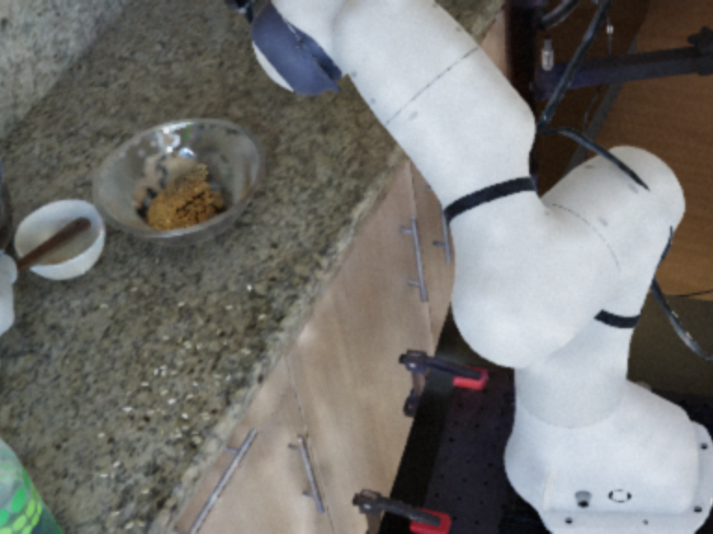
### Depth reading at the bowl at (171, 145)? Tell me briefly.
The bowl at (171, 145) sits about 1.70m away.

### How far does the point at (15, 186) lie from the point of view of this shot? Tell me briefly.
Its depth is about 1.75m.

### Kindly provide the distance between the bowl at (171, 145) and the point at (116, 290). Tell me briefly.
My estimate is 0.25m.

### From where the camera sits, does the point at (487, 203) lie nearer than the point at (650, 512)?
yes

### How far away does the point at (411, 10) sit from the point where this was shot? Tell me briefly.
Roughly 1.02m.

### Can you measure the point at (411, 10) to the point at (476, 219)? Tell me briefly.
Looks like 0.19m.

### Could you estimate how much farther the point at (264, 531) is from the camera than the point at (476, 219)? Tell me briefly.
Approximately 0.65m.

